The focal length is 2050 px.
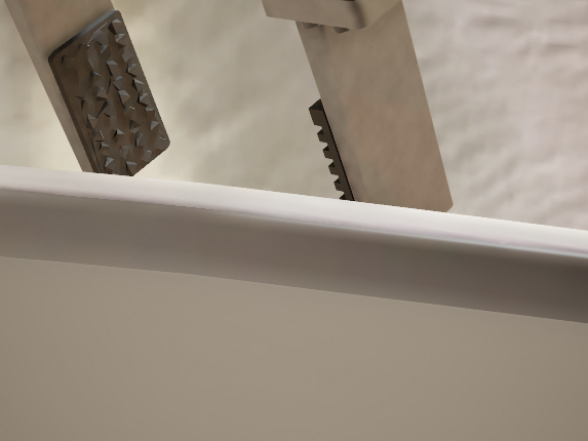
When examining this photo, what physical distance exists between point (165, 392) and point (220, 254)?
4.0 centimetres

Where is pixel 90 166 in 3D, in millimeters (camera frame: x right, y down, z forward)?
(-48, -13, 479)

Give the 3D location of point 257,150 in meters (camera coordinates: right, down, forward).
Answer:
(-0.012, -0.022, 0.648)

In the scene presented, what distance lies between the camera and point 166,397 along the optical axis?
0.387 meters

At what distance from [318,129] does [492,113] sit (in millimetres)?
55

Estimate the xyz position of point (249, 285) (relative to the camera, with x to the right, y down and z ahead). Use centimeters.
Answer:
(-0.8, 1.2, 37.4)

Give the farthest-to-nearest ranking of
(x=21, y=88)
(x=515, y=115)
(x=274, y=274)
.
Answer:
(x=21, y=88) > (x=515, y=115) > (x=274, y=274)

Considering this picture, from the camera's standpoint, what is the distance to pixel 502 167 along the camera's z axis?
627 millimetres

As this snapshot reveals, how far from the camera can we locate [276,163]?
64.8cm

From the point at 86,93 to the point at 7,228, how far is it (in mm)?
112

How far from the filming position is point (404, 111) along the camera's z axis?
1.364ft

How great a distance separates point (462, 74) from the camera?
62.2 cm

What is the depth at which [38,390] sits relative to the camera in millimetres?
392

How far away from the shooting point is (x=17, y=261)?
1.253ft

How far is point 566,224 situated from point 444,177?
20.3 centimetres

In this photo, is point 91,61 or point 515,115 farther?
point 515,115

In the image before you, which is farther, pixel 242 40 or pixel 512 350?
pixel 242 40

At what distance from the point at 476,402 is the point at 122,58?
0.147 meters

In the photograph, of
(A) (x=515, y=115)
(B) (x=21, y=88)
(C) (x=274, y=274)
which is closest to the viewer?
(C) (x=274, y=274)

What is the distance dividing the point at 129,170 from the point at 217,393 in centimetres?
11.2

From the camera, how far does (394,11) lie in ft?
1.333

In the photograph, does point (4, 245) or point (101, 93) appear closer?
point (4, 245)

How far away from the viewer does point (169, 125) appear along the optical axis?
2.143 feet
